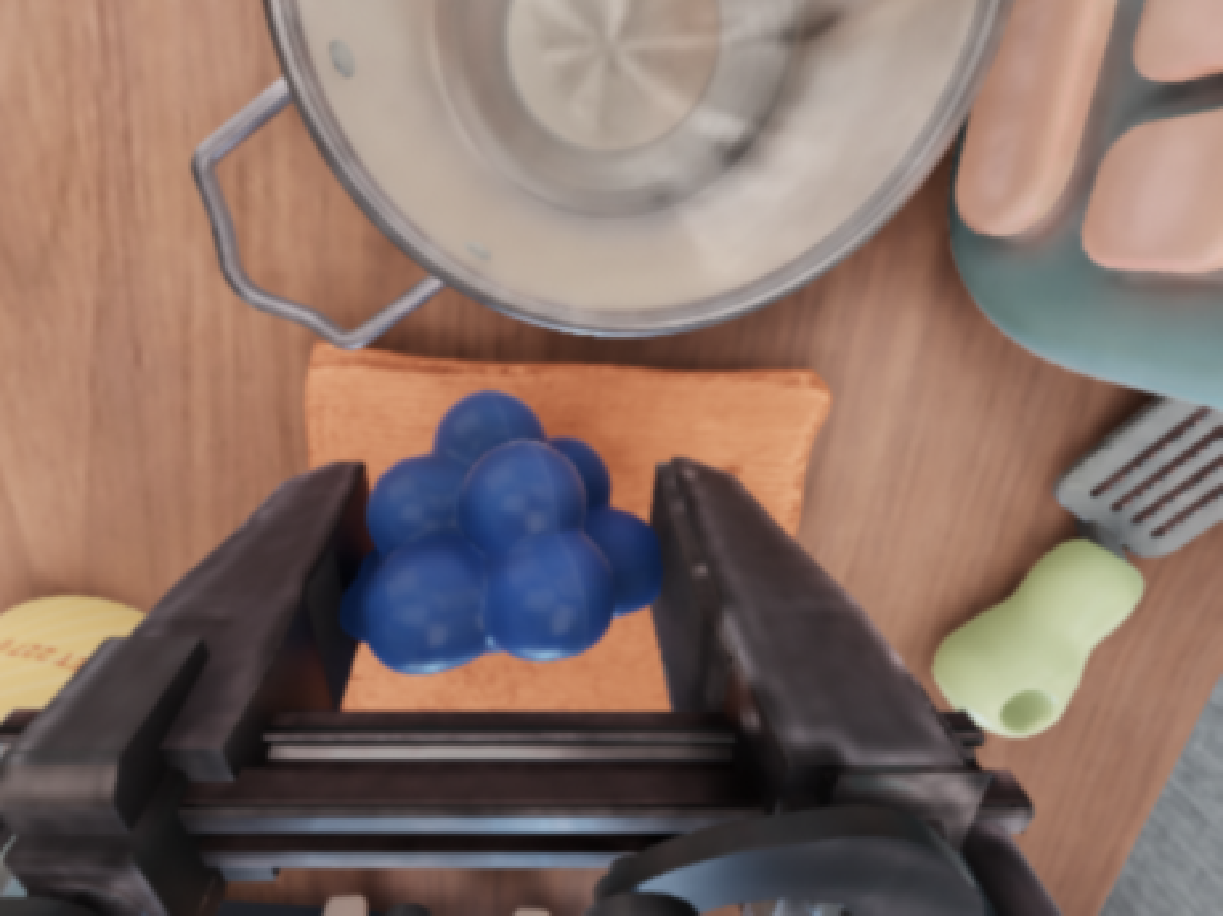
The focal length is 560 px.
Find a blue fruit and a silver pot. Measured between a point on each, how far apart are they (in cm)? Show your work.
Blue fruit: pixel (484, 534), depth ≈ 7.1 cm
Silver pot: pixel (510, 150), depth ≈ 10.3 cm
Offset in the image plane ≈ 6.3 cm
Depth offset = 10.3 - 7.1 = 3.2 cm
Total distance = √(offset in the image plane² + depth offset²) = √(6.3² + 3.2²) = 7.1 cm
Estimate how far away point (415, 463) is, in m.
0.079
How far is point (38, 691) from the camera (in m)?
0.109
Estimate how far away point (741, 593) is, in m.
0.062
